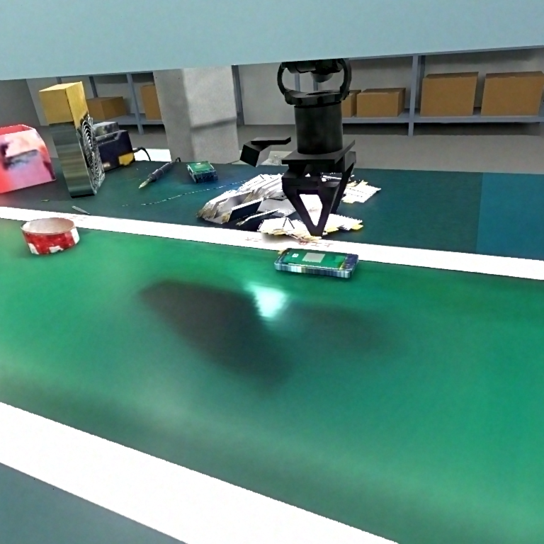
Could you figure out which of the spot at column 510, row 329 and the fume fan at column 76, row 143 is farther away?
The fume fan at column 76, row 143
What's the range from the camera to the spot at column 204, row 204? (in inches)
36.4 inches
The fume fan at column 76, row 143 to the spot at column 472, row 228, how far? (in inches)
32.4 inches
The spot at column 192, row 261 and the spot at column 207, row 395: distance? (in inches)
11.8 inches
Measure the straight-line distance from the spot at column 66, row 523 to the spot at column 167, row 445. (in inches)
3.5 inches
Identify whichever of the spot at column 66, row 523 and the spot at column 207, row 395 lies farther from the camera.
The spot at column 207, row 395
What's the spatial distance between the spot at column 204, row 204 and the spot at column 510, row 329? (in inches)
24.8 inches
